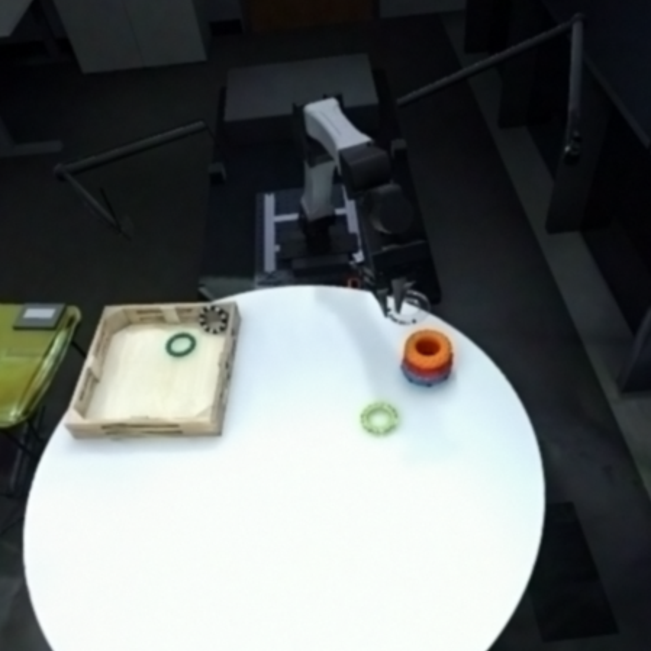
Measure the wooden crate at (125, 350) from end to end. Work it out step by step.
Physical size ≈ 29.1 cm
Endpoints: (81, 371), (231, 369)
Size in the image = √((231 - 81)² + (371 - 369)²) = 150 px
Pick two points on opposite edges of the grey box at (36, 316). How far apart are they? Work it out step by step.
Physical size ≈ 13.8 cm
Endpoints: (17, 316), (62, 316)
Size in the image = 62 - 17 = 45 px
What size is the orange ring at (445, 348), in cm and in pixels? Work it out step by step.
Physical size ≈ 8.7 cm
Endpoints: (404, 348), (452, 348)
Size in the image = 452 - 404 = 48 px
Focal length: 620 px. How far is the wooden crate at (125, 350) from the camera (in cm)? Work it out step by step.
Distance from the camera = focal length × physical size / size in the image = 620 × 29.1 / 150 = 120.3 cm
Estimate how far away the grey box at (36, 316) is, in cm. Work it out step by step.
Distance from the camera = focal length × physical size / size in the image = 620 × 13.8 / 45 = 190.1 cm
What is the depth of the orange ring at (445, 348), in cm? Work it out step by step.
Distance from the camera = focal length × physical size / size in the image = 620 × 8.7 / 48 = 112.4 cm
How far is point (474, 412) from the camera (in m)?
1.145
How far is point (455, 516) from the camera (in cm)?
102.3
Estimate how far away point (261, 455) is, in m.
1.118
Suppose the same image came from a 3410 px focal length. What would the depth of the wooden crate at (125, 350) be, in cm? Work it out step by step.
Distance from the camera = focal length × physical size / size in the image = 3410 × 29.1 / 150 = 661.5 cm
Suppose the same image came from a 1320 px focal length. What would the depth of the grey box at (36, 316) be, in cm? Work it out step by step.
Distance from the camera = focal length × physical size / size in the image = 1320 × 13.8 / 45 = 404.8 cm
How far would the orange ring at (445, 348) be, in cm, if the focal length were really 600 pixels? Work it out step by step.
Distance from the camera = focal length × physical size / size in the image = 600 × 8.7 / 48 = 108.8 cm
